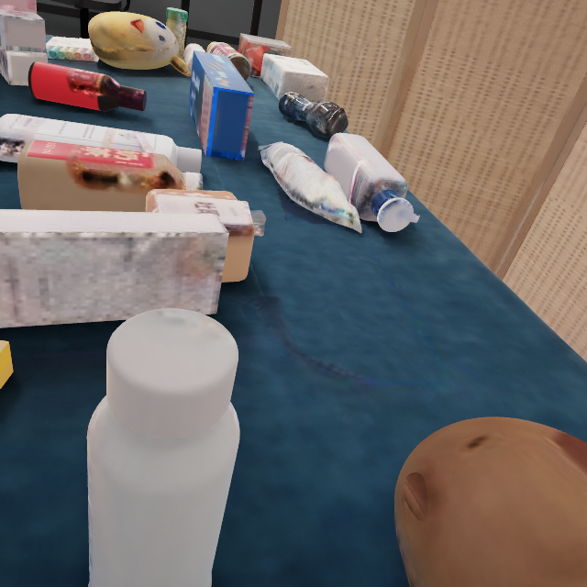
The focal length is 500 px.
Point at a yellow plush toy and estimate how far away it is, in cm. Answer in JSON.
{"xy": [143, 33], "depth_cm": 90.2}
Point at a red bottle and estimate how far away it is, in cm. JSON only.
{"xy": [68, 79], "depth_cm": 68.1}
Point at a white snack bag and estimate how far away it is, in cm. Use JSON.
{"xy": [313, 182], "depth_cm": 57.4}
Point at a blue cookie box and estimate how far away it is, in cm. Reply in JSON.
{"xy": [209, 103], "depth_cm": 63.6}
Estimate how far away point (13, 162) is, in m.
0.530
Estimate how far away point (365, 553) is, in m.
0.254
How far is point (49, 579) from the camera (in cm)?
21.5
